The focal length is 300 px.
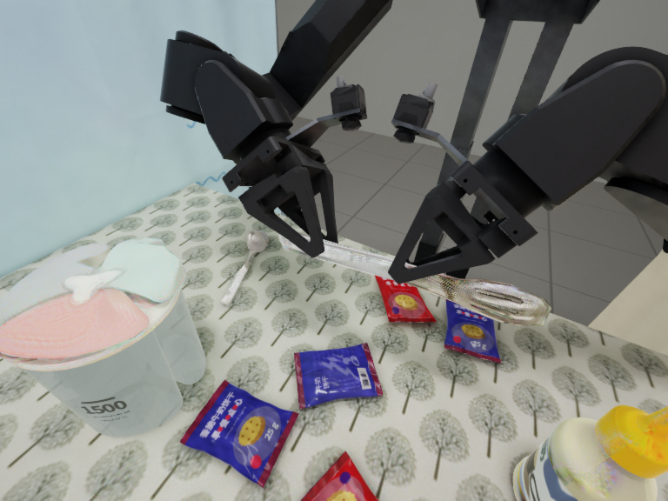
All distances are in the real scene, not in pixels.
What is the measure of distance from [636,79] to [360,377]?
33.4 centimetres

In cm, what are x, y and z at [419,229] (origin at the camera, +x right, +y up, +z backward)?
(6.7, 1.7, -23.4)

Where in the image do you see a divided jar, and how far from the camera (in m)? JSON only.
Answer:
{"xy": [89, 299], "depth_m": 0.241}

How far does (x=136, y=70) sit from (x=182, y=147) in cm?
16.6

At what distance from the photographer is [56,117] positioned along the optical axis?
0.46 m

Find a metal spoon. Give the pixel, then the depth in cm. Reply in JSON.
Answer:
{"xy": [261, 241], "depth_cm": 55.9}

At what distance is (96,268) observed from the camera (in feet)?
0.89

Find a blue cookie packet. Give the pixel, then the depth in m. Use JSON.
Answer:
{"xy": [219, 426], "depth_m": 0.300}

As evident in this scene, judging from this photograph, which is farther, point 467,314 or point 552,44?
point 552,44

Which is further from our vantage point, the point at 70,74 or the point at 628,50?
the point at 70,74

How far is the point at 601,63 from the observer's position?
0.18 meters

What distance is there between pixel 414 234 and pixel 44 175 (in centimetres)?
58.0

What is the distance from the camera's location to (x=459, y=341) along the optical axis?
0.40 m

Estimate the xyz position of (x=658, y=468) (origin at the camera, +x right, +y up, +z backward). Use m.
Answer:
(0.193, -0.129, -0.178)

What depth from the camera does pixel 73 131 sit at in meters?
0.49

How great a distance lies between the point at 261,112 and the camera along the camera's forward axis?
10.15 inches

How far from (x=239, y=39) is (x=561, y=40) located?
682mm

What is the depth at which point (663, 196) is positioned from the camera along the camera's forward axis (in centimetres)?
18.3

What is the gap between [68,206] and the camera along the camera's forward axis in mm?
513

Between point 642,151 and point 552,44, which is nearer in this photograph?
point 642,151
